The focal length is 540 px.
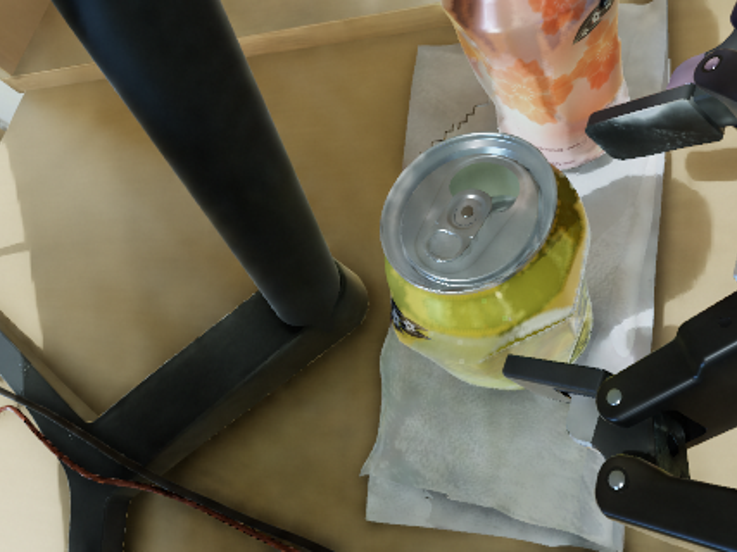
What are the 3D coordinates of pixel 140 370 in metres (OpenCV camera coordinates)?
(-0.144, 0.060, 0.350)

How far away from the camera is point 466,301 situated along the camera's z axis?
5.96 inches

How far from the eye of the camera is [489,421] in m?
0.24

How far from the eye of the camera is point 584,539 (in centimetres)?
21.9

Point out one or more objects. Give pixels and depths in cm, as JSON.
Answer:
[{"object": "dark cable", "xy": [66, 425], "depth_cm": 32.6}, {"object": "yellow can", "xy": [453, 235], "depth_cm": 16.0}]

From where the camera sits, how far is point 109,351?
0.37 m

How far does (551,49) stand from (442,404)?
0.16 metres

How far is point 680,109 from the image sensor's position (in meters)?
0.16

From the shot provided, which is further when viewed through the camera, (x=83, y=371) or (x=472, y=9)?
(x=83, y=371)

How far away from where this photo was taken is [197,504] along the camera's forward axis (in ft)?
0.92

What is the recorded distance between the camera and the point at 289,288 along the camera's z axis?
24.5cm

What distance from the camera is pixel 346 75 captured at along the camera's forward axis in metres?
0.38

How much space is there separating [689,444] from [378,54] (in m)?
0.32

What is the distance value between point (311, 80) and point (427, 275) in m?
0.28

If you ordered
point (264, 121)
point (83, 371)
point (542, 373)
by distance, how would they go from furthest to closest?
point (83, 371), point (264, 121), point (542, 373)

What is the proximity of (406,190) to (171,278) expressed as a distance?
0.25 m

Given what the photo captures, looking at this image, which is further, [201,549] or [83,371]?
[83,371]

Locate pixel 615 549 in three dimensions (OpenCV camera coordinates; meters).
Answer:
(0.098, 0.108, 0.209)
